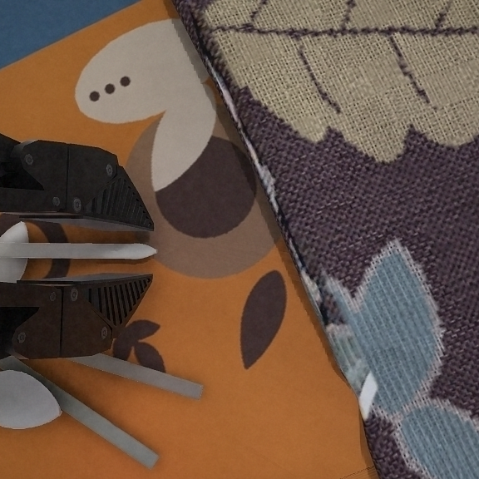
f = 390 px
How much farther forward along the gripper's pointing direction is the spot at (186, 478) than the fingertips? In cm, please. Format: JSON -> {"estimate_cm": 1.5}
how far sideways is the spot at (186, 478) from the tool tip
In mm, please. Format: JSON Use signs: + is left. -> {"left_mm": -29}
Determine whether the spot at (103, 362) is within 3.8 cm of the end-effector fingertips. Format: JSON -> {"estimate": false}
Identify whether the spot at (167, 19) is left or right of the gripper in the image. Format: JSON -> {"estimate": "right"}
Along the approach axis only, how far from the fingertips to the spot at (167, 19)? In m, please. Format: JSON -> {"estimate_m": 0.014}
